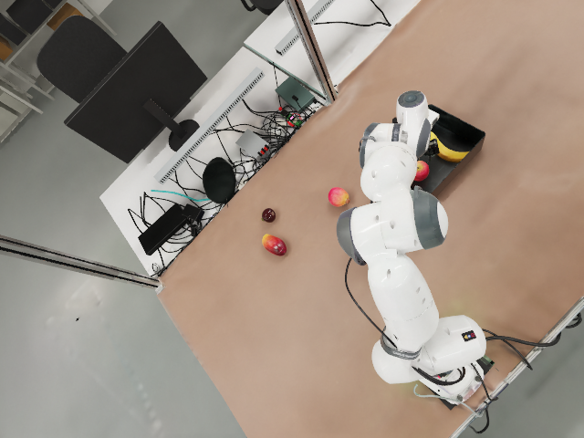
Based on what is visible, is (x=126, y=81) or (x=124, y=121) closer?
(x=126, y=81)

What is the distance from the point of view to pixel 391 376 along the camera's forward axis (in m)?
0.790

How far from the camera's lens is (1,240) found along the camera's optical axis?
3.316 feet

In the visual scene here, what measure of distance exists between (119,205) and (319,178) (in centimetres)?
112.5

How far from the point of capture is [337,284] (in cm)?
131.1

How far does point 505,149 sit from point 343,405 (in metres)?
1.057

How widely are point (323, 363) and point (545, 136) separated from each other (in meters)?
1.110

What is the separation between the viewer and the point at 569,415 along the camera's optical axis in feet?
4.961

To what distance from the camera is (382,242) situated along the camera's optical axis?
2.196ft

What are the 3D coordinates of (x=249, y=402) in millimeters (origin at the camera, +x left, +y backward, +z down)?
(154, -1277, 668)

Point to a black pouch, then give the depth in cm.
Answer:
(219, 181), 163.9 cm

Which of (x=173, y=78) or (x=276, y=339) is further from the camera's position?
(x=173, y=78)

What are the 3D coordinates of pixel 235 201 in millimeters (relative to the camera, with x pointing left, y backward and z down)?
(256, -1605, -81)

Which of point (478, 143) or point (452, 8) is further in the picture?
point (452, 8)

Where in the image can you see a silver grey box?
[258, 151]

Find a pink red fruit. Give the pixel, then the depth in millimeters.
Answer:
(340,200), 1356 millimeters

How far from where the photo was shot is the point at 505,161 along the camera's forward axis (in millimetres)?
1246

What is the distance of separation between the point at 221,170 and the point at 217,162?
0.148 feet

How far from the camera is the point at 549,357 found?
5.262ft

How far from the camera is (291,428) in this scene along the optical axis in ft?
3.927
